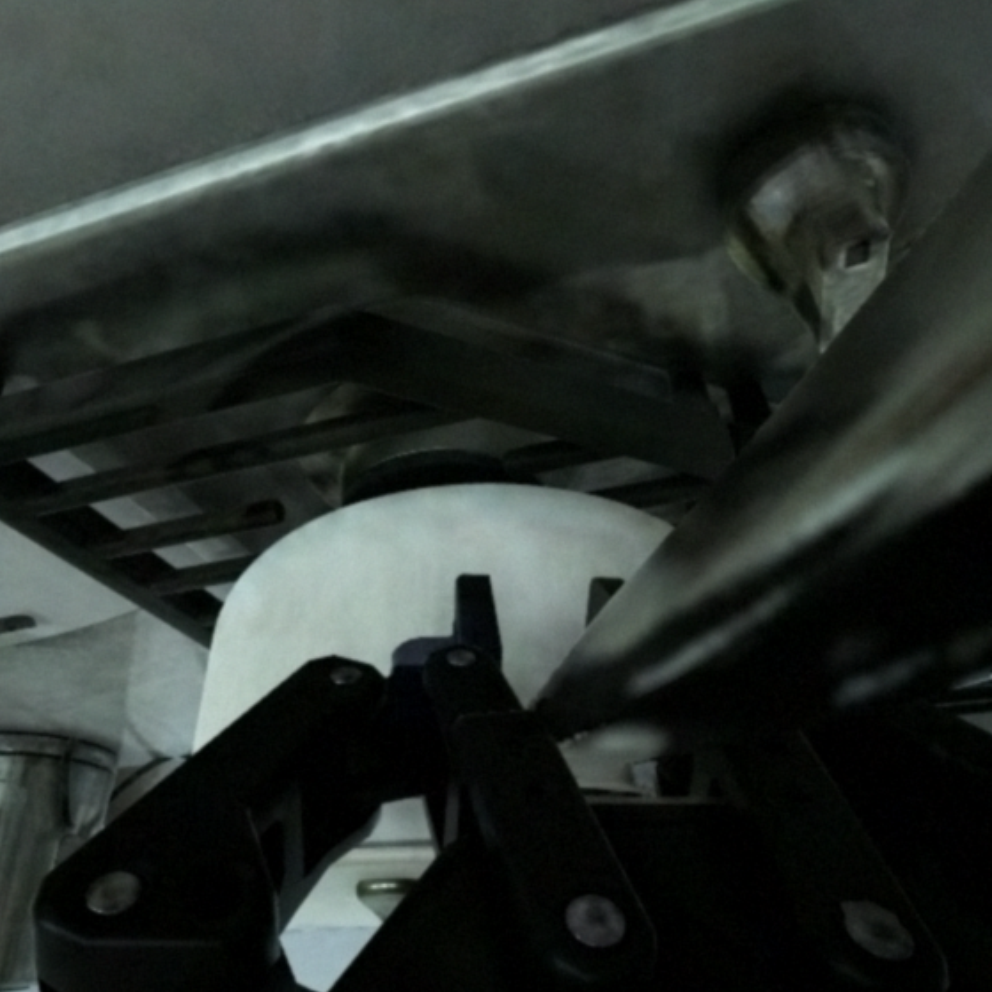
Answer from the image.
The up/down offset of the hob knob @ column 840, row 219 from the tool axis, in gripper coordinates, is 84 mm up.
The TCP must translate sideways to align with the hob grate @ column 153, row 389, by 100 mm to the left.
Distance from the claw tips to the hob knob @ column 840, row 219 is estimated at 111 mm.
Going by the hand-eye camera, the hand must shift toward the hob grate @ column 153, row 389 up.
